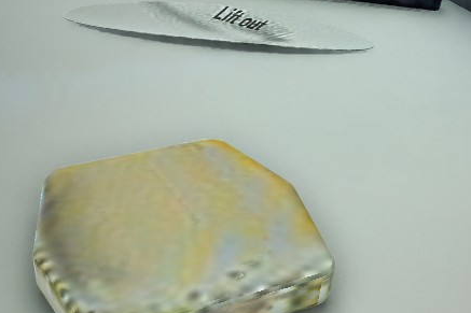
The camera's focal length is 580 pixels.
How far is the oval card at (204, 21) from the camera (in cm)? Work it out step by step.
Actual size ≈ 15.3 cm
Edges: (72, 9), (364, 36)
Size in the image = √((364 - 72)² + (36 - 9)²) = 293 px
Distance = focal length · actual size / size in the image = 580 · 15.3 / 293 = 30.3 cm
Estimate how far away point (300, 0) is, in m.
0.37
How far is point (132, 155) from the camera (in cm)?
16.8
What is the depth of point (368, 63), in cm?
29.3
